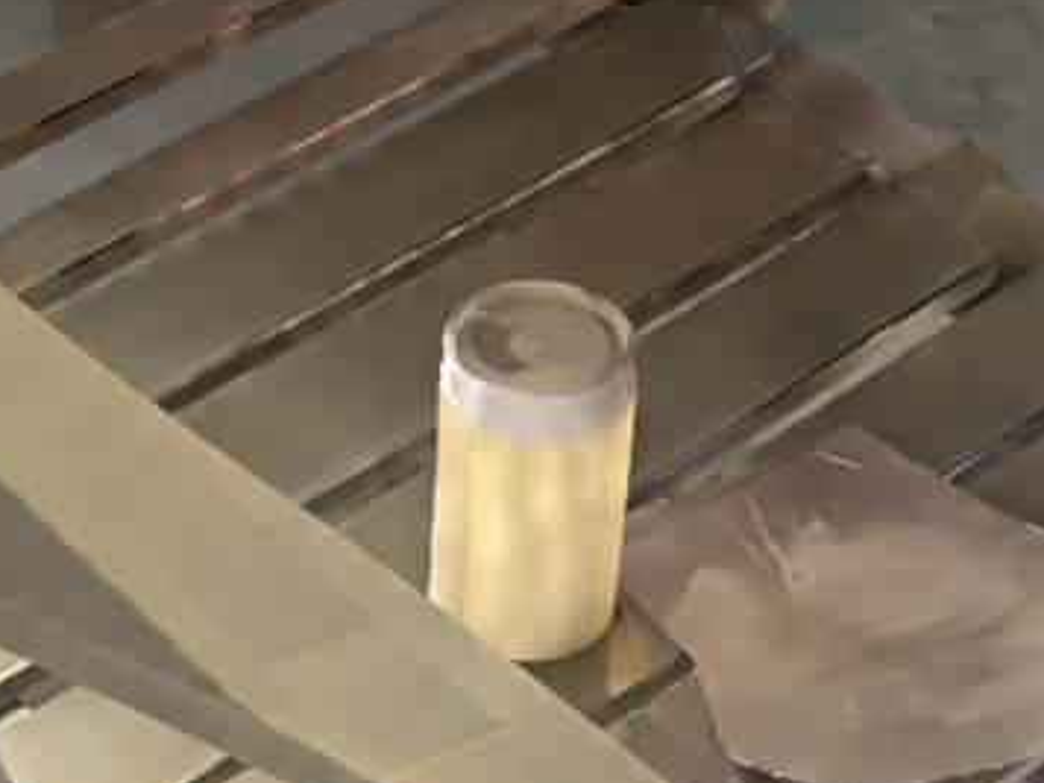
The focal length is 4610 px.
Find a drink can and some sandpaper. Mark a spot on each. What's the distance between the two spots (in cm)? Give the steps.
Drink can: pixel (546, 529), depth: about 136.2 cm
Sandpaper: pixel (919, 643), depth: about 138.7 cm
Difference across the image: about 11.6 cm
Depth difference = 138.7 - 136.2 = 2.5 cm
Distance = sqrt(difference across the image^2 + depth difference^2) = sqrt(11.6^2 + 2.5^2) = 11.9 cm
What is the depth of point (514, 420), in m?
1.34
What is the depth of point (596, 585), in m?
1.39
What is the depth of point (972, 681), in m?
1.35
